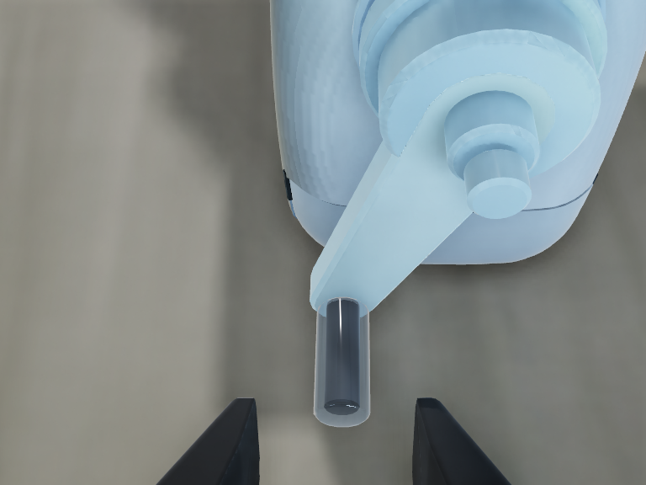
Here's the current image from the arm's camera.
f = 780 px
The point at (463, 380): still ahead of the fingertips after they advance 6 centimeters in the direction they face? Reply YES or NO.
NO
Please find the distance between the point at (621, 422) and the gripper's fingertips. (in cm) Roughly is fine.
6
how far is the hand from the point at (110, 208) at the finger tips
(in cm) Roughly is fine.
8
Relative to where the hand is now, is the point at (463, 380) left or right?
right
